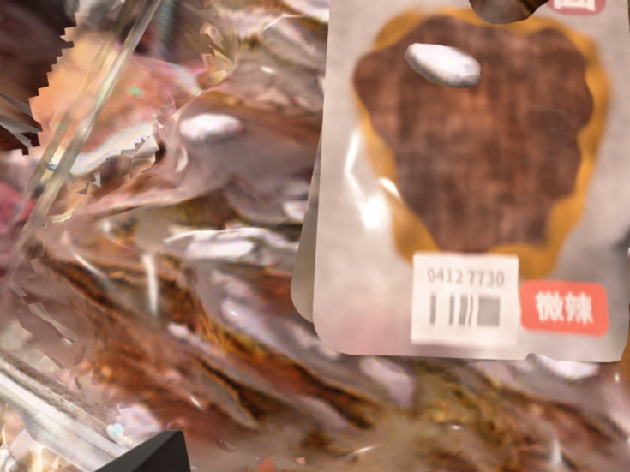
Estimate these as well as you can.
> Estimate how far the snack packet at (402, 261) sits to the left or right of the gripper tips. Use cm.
left: 1.0 cm
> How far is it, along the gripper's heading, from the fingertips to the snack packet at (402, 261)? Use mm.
64 mm
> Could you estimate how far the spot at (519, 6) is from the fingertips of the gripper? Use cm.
11.9 cm
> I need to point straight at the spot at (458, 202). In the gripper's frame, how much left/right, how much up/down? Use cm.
right: 0.2 cm, up: 1.3 cm
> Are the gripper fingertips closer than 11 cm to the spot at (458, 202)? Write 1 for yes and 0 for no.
1
